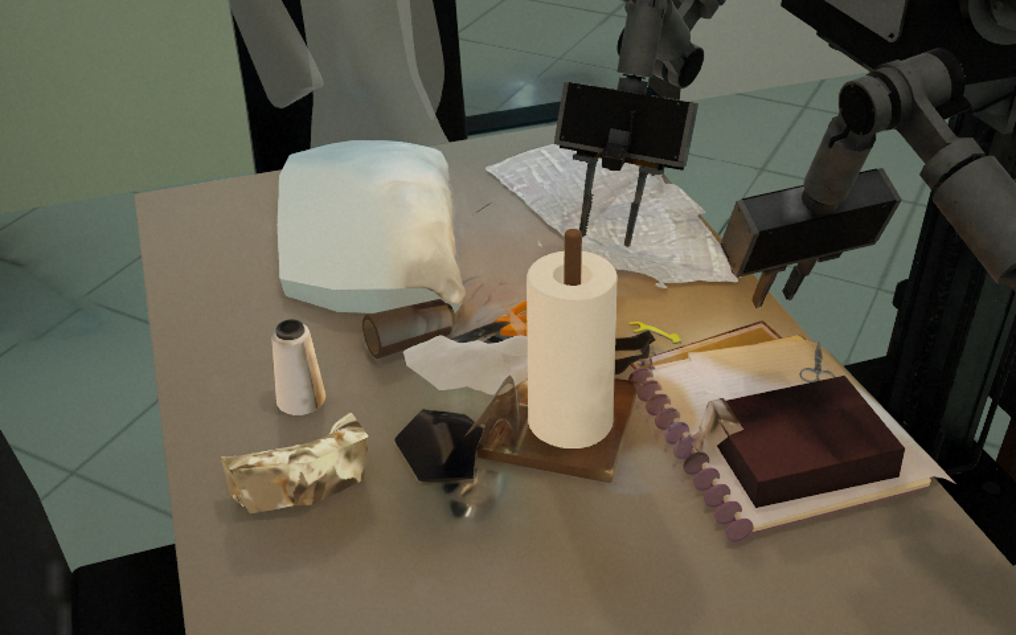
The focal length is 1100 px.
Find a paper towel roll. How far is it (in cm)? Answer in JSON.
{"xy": [568, 338], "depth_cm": 111.9}
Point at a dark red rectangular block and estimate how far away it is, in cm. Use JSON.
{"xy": [824, 433], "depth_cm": 116.5}
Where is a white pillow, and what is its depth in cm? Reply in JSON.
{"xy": [369, 201], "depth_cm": 149.6}
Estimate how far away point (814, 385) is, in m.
1.23
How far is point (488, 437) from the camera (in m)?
1.22
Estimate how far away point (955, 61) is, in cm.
95.8
